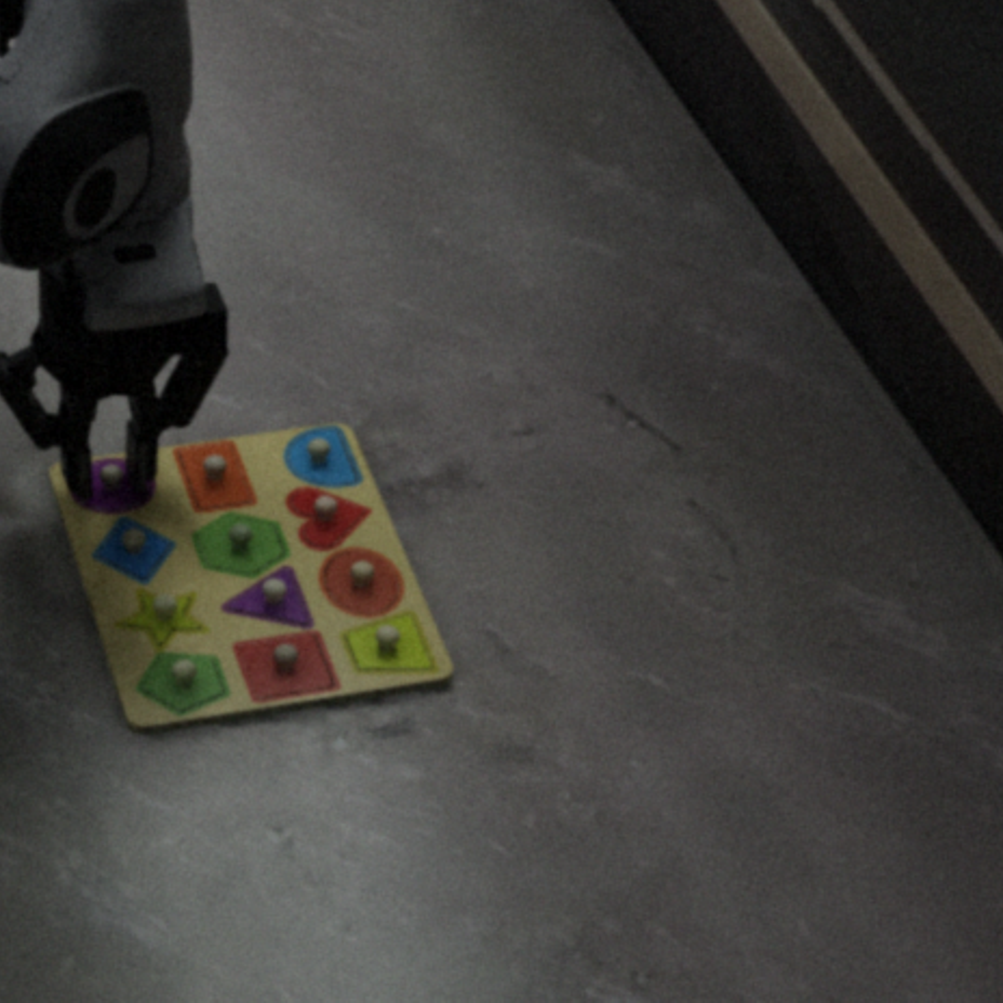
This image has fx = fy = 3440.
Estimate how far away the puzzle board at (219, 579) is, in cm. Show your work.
Physical size ≈ 18.1 cm
Edge pixels: (86, 601), (404, 550)
Size in the image = √((404 − 86)² + (601 − 550)²) = 322 px
Distance from the camera = focal length × physical size ÷ size in the image = 3440 × 18.1 ÷ 322 = 193.4 cm
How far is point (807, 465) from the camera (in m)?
2.02
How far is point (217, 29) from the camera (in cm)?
234.5
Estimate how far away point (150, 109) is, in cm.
174.6
